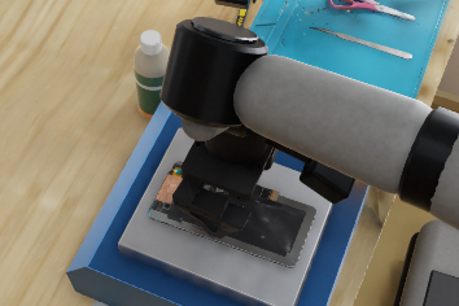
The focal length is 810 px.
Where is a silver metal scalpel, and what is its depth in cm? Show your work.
Location: (387, 51)
Edges: (311, 27), (410, 57)
Apparent size = sqrt((410 - 311)^2 + (57 - 27)^2) = 103 px
Actual size: about 14.2 cm
Distance from the camera = focal length * actual size / apparent size = 810 * 14.2 / 103 = 111.7 cm
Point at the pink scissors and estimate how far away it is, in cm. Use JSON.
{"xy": [376, 8], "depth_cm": 113.5}
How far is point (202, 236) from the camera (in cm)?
80.5
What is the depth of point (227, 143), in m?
0.672
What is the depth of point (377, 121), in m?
0.491
